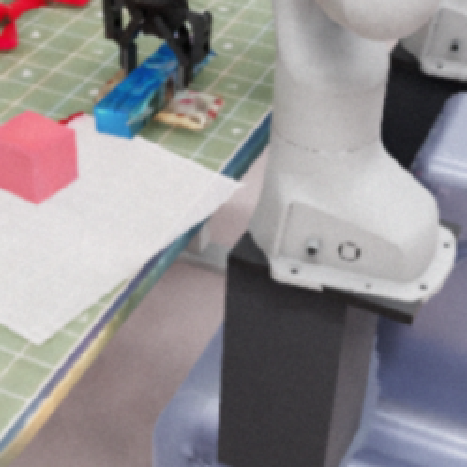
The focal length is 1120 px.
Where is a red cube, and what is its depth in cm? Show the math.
Location: (36, 165)
Edge pixels: (29, 110), (34, 204)
Apparent size = sqrt((34 - 29)**2 + (204 - 110)**2) = 94 px
Physical size ~ 11.1 cm
Depth = focal length * physical size / apparent size = 1120 * 11.1 / 94 = 132.3 cm
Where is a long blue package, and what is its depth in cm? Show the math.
Location: (122, 111)
Edge pixels: (124, 79), (157, 114)
Apparent size = sqrt((157 - 124)**2 + (114 - 79)**2) = 48 px
Physical size ~ 5.9 cm
Depth = focal length * physical size / apparent size = 1120 * 5.9 / 48 = 137.7 cm
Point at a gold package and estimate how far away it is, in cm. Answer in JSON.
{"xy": [197, 117], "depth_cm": 137.1}
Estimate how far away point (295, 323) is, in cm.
121.1
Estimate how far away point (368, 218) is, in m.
1.112
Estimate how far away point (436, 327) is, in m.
1.399
